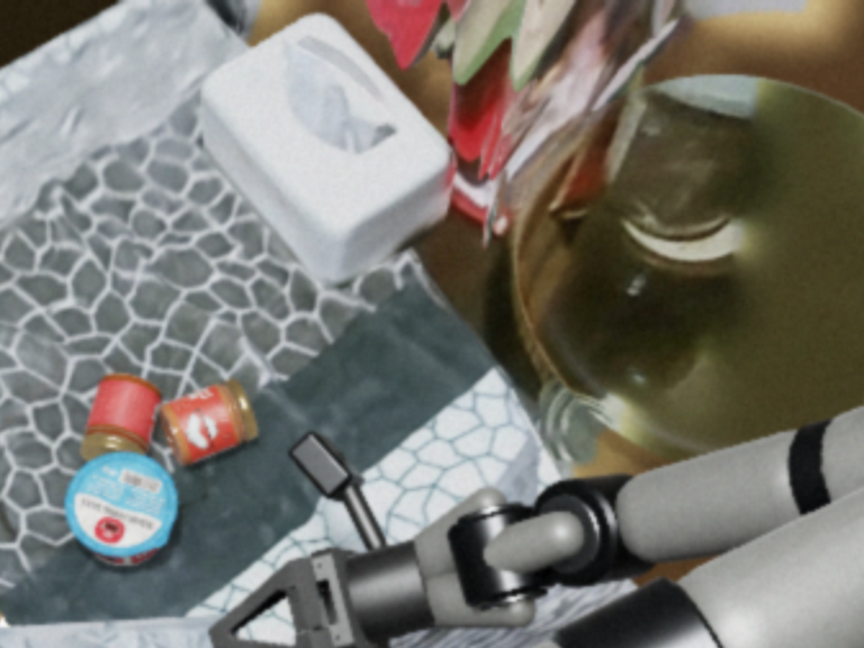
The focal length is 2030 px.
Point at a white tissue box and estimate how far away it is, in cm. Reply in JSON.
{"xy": [320, 171], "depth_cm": 153.0}
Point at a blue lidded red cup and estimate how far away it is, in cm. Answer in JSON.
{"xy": [129, 495], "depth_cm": 146.9}
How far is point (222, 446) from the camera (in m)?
1.50
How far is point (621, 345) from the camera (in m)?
1.56
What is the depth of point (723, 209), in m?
1.61
